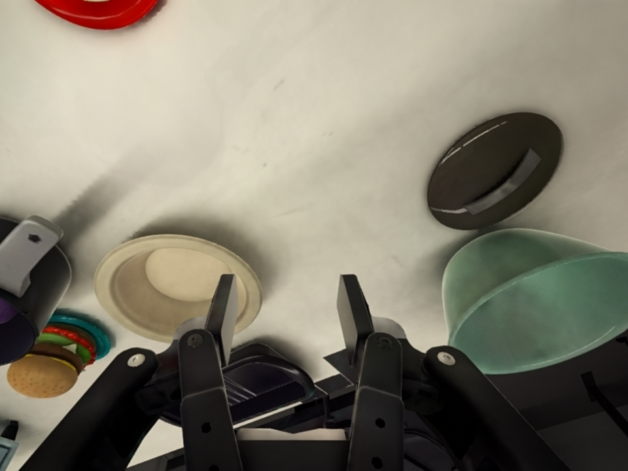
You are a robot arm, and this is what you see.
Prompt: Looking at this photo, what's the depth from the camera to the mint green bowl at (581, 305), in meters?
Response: 0.329m

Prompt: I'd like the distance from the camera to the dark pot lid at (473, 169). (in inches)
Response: 10.5in

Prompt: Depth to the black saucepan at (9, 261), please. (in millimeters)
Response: 186mm

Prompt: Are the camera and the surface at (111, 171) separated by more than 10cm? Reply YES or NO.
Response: YES

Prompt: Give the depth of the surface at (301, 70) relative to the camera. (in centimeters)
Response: 20.9cm

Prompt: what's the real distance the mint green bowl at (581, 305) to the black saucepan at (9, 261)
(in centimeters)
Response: 50.2cm

